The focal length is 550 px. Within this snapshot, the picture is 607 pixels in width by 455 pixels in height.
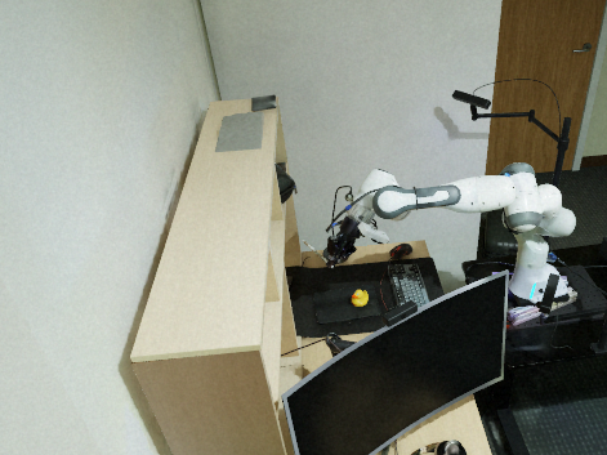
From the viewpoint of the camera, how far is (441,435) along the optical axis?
5.664ft

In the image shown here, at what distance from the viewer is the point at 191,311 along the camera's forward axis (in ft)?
3.951

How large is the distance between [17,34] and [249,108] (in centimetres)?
115.1

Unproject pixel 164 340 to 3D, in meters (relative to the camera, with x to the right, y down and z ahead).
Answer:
(-0.275, 0.226, 1.144)

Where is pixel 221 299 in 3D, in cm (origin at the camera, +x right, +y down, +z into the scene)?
(-17.5, 15.6, 122.3)

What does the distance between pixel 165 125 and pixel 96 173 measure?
546mm

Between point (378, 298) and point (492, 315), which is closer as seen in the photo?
point (492, 315)

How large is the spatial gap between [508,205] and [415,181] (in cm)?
113.5

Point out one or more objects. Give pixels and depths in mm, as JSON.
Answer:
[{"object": "grey flat rectangle", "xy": [242, 130], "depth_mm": 1858}, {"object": "black monitor", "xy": [422, 364], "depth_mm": 1524}, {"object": "black flat tablet", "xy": [343, 308], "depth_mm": 2201}]

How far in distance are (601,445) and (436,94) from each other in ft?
5.799

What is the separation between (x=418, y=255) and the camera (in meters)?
2.434

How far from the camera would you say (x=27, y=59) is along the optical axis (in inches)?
36.39

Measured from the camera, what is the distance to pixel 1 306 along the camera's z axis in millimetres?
797

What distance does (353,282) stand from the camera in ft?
7.661

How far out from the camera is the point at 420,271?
2.345 meters

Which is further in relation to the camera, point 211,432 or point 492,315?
point 492,315

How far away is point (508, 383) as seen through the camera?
240.7 cm

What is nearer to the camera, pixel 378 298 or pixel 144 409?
pixel 144 409
